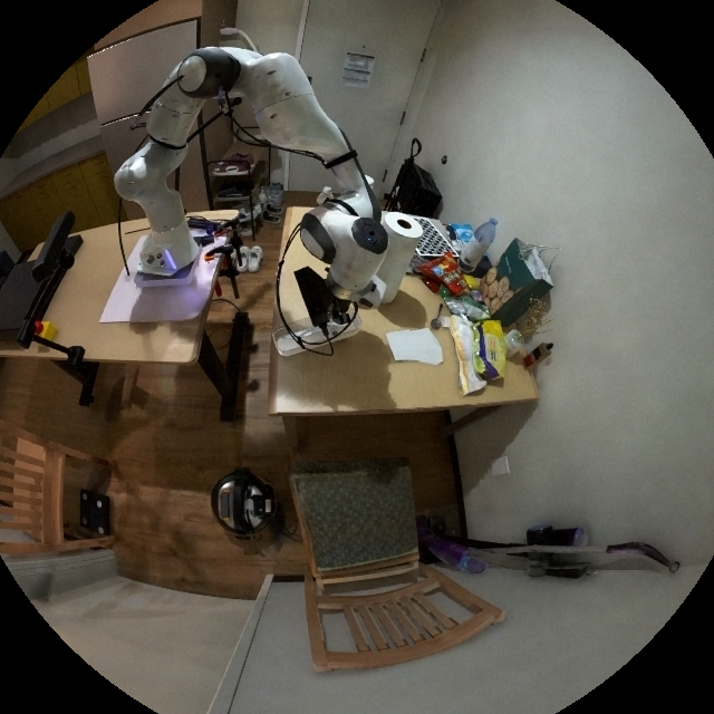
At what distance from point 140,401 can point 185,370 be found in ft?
1.135

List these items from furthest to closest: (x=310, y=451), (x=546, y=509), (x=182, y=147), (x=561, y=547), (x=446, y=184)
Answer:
(x=446, y=184)
(x=310, y=451)
(x=546, y=509)
(x=561, y=547)
(x=182, y=147)

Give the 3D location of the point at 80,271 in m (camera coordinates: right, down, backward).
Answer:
(-1.092, -0.338, -0.691)

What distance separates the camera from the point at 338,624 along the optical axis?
568 millimetres

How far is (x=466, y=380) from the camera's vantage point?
812 mm

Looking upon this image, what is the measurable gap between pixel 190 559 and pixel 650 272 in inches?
82.36

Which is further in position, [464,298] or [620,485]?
[464,298]

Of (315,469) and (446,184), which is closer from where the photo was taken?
(315,469)

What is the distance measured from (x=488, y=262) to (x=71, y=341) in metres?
1.676

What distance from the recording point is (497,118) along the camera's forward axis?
2.967ft

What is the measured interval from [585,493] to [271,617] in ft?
3.516

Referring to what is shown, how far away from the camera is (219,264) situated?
80.8cm

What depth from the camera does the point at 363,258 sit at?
450 millimetres

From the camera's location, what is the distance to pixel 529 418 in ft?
3.041

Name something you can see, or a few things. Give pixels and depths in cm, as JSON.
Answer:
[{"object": "green snack bag", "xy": [457, 305], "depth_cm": 93.0}, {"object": "white napkin", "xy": [416, 341], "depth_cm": 86.0}, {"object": "wooden chair", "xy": [330, 659], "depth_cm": 34.2}]

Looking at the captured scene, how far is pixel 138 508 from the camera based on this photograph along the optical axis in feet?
3.320

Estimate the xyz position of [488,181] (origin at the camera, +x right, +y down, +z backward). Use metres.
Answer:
(0.644, -0.863, -1.091)

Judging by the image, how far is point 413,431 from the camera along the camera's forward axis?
4.992 ft
